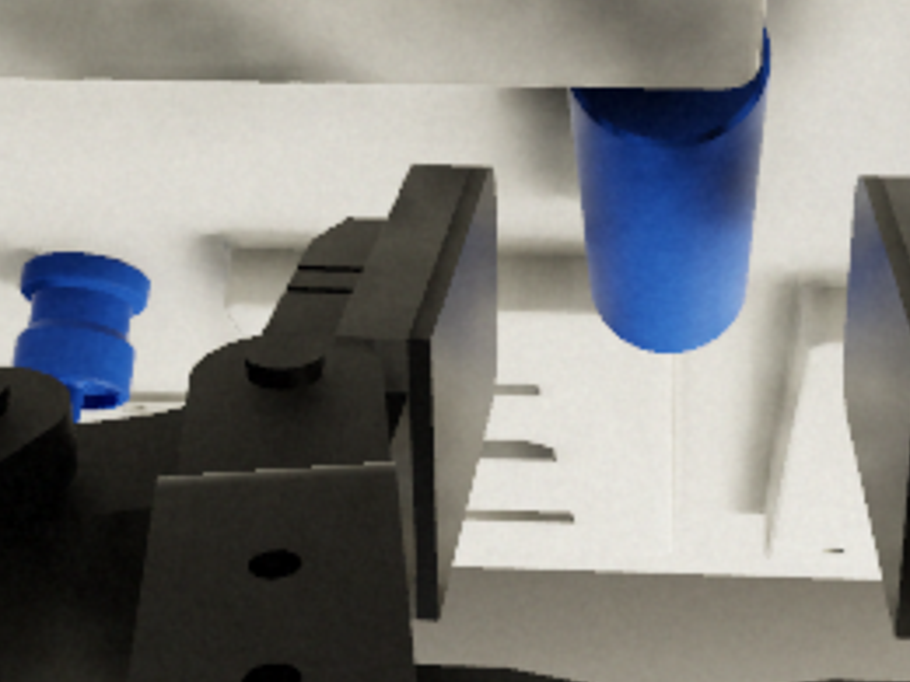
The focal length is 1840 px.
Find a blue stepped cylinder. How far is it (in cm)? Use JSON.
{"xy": [99, 292], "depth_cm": 21.2}
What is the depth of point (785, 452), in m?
0.249
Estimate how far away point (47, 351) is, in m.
0.207
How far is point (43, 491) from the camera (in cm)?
10.8
